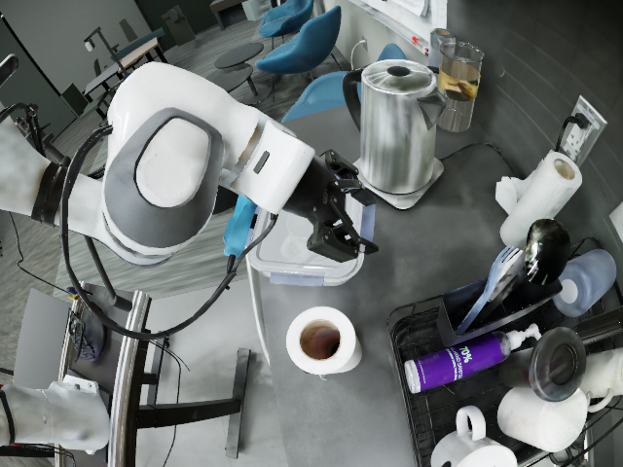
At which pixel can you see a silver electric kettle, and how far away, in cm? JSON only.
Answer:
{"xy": [394, 94], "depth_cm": 33.6}

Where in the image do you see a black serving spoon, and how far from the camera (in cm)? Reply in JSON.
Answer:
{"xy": [554, 252], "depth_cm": 21.1}

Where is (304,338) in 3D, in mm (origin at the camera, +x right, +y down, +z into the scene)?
(-7, 103, 254)

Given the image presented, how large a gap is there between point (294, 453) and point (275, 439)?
949 mm

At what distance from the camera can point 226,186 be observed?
25.9cm

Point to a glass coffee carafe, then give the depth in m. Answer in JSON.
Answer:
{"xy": [459, 107], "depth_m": 0.515}

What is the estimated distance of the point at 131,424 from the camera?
38.6 cm

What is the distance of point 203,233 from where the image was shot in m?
1.72

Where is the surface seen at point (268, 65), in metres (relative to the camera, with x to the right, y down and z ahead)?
(-0.324, -1.255, 1.755)

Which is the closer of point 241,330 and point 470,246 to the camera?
point 470,246

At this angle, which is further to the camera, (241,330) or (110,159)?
(241,330)

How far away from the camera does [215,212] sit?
68.26 inches

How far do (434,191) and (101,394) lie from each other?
32.96 inches

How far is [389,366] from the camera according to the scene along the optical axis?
386 mm

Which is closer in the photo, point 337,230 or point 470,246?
point 337,230

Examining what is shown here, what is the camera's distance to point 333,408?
371 millimetres

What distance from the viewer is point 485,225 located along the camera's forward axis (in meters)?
0.46

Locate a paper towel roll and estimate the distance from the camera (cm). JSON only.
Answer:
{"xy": [549, 189], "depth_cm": 27.7}

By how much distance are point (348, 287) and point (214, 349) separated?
1170 mm

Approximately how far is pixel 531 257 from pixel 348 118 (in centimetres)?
57.5

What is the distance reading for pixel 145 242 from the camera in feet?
0.54

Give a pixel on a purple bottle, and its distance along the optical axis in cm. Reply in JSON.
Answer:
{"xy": [456, 357], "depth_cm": 29.3}
